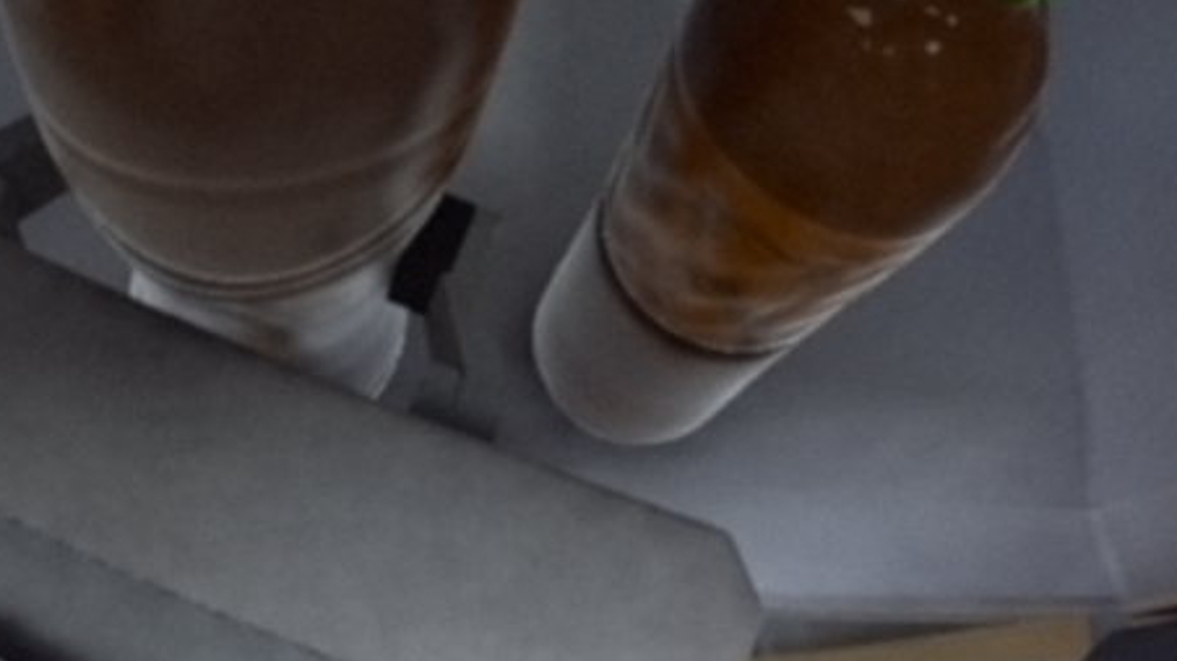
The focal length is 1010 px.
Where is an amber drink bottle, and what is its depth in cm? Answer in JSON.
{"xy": [821, 121], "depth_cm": 14.2}
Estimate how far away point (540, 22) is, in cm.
35.0
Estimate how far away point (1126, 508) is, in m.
0.31
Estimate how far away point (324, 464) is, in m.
0.14
